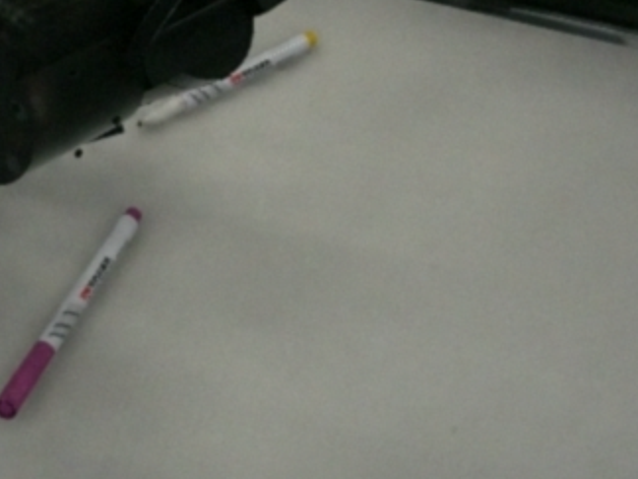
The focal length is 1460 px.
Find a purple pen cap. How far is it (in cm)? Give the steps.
Pixel: (18, 383)
Endpoints: (0, 416), (48, 343)
Apparent size = √((48 - 0)² + (416 - 343)²) = 87 px
Real size ≈ 4.2 cm
Distance from the camera = focal length × real size / apparent size = 1460 × 4.2 / 87 = 70.5 cm
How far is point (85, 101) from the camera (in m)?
0.482
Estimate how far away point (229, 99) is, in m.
0.838
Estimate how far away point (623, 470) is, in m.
0.685
